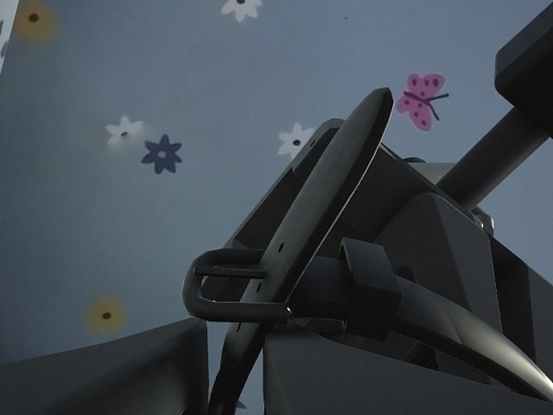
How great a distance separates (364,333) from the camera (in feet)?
0.245

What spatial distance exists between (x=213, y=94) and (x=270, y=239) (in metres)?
0.427

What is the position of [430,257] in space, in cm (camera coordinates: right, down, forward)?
(3.4, 1.1, 14.5)

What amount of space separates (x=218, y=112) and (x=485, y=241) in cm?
46.6

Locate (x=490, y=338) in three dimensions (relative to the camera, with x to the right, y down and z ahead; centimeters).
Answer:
(2.8, 1.7, 8.4)

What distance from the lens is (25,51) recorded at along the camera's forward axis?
1.919ft

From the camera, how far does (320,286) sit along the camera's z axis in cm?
7.9

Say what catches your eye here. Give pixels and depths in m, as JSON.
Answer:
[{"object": "black wristwatch", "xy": [285, 280], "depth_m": 0.074}]

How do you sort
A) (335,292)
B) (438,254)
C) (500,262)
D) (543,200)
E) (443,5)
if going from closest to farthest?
(335,292) < (438,254) < (500,262) < (443,5) < (543,200)

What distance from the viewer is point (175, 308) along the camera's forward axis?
645 millimetres

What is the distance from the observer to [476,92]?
60.0 centimetres

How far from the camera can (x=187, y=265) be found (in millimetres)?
635

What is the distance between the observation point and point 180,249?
631mm

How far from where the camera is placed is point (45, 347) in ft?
2.146

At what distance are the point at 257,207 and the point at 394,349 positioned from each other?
5.7 centimetres

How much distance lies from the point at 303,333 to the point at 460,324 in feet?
0.069

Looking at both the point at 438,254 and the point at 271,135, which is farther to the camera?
the point at 271,135

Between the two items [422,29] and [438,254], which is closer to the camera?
[438,254]
